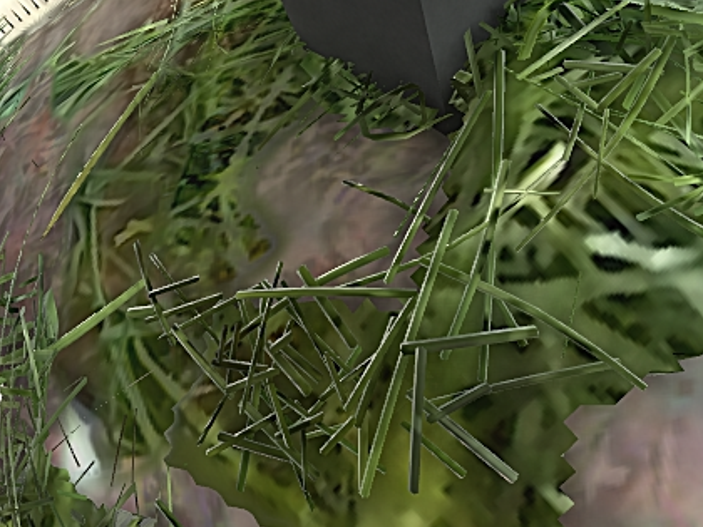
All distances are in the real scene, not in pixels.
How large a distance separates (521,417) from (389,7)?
0.200 metres

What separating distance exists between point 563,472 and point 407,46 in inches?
8.52

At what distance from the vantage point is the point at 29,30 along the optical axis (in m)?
0.565

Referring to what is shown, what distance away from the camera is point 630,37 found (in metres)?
0.257

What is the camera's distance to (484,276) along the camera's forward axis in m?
0.253

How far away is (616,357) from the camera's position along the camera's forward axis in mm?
226

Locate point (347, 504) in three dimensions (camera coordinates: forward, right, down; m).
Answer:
(0.247, -0.005, 0.104)

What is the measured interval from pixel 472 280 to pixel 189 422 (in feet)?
0.560

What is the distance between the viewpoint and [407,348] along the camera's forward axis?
0.224m

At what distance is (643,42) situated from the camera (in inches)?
9.77

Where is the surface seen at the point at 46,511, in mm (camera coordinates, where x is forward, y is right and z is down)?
(312, -195, 135)

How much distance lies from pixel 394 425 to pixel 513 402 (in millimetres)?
53

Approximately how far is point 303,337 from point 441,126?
5.55 inches

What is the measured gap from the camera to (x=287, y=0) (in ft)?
1.168

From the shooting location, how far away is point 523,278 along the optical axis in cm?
24.7

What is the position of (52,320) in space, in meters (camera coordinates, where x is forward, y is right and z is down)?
(0.379, -0.209, 0.031)

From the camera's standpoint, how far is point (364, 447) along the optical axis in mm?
242
